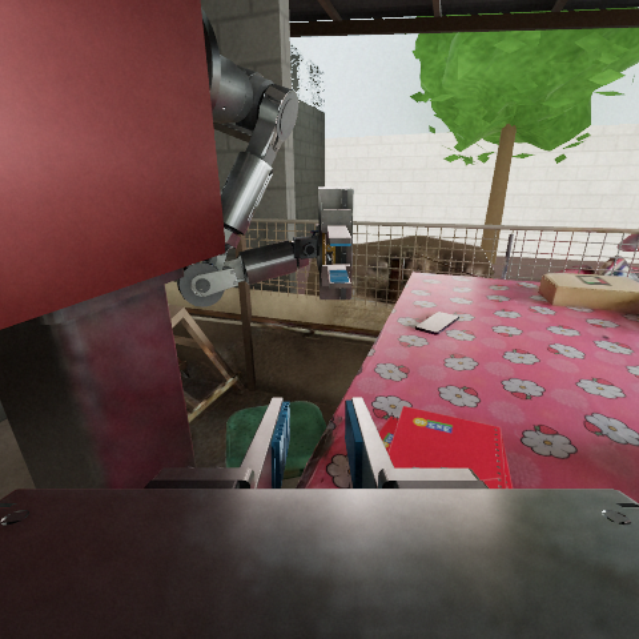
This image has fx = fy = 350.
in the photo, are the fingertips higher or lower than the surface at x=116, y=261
lower
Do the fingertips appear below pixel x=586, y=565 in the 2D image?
nope
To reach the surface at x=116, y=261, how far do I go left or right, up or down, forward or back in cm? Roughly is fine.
left by 16 cm, then up by 8 cm, then forward by 11 cm
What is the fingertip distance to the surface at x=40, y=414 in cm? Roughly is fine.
about 28 cm
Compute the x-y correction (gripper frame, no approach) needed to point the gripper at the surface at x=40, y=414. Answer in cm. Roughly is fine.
left by 25 cm, then down by 5 cm
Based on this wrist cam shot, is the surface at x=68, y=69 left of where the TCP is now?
yep
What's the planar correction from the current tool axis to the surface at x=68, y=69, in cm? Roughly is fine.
left by 16 cm, then up by 20 cm
